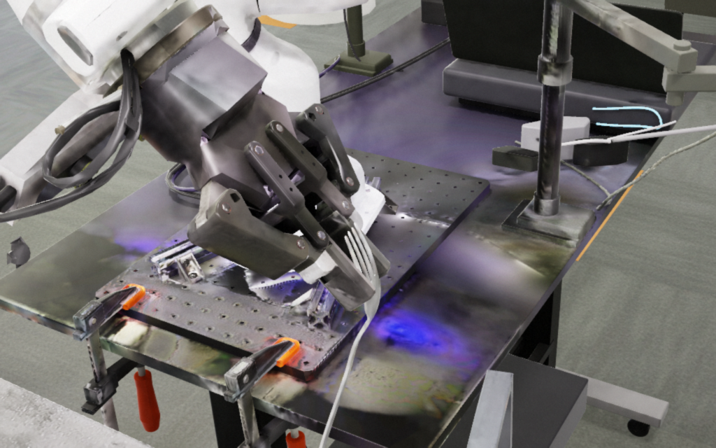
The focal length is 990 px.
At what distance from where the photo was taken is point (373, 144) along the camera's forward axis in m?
1.488

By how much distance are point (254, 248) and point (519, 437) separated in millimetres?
1414

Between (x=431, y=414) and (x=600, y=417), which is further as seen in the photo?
(x=600, y=417)

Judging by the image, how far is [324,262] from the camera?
532 mm

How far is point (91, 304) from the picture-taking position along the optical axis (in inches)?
42.94

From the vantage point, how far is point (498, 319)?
110.5cm

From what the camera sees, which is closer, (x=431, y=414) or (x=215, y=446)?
(x=431, y=414)

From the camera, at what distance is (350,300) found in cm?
54.9

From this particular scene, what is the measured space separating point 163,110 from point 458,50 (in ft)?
3.655

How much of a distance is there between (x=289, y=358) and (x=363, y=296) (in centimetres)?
50.8

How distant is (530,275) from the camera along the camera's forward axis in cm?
117.5

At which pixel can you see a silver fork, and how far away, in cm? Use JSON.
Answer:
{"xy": [371, 310], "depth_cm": 56.3}

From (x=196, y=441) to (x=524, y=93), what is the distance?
1.199 meters

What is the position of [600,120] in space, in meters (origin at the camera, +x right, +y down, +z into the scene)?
(0.357, -0.153, 1.458)

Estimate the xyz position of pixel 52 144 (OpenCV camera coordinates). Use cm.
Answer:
(-14.5, -3.8, 47.1)

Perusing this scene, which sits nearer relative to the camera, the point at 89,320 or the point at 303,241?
the point at 303,241

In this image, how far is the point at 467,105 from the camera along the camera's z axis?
159.2 centimetres

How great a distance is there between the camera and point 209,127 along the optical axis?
1.679 ft
